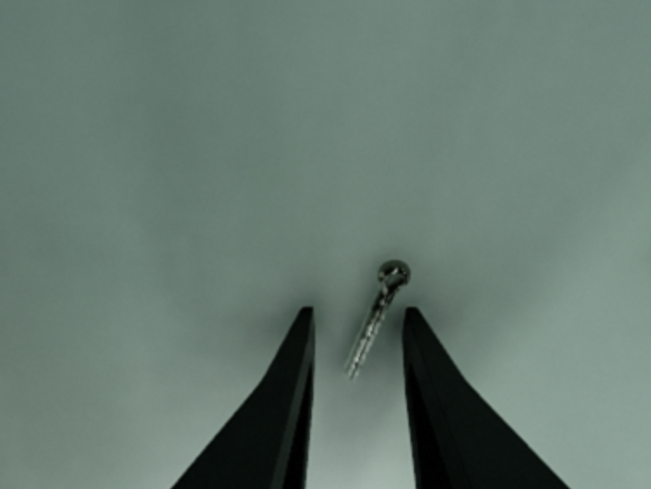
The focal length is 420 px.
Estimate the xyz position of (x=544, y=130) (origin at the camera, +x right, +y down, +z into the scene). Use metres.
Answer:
(0.043, -0.022, 0.082)

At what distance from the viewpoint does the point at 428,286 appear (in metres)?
0.11

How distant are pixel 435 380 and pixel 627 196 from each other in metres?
0.06

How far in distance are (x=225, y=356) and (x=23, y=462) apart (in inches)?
5.62

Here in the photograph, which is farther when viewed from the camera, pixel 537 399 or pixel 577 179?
pixel 537 399

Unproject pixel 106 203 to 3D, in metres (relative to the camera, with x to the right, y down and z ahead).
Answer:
(-0.049, -0.009, 0.099)

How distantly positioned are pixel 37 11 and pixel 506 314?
0.408 feet

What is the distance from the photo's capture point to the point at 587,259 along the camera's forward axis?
0.10 meters

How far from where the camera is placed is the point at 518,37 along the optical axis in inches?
2.81

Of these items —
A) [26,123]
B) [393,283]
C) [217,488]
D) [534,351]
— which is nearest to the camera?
[217,488]

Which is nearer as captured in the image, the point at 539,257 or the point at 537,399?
the point at 539,257

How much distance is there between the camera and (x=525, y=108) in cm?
7.9

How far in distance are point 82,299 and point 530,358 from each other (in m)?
0.14

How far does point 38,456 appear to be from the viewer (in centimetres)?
19.9

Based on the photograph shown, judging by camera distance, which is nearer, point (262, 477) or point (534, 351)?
point (262, 477)

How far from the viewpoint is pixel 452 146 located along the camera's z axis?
8.5 centimetres

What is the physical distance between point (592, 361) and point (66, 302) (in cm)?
16.3

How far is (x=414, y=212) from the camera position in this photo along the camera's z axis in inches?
3.80

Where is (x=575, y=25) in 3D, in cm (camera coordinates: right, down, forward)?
(4.2, -3.6, 7.0)

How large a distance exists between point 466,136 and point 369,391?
10.1 cm

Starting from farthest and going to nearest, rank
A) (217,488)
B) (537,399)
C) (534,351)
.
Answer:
(537,399) → (534,351) → (217,488)

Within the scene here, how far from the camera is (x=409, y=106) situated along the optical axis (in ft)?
0.26

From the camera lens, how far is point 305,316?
113 mm
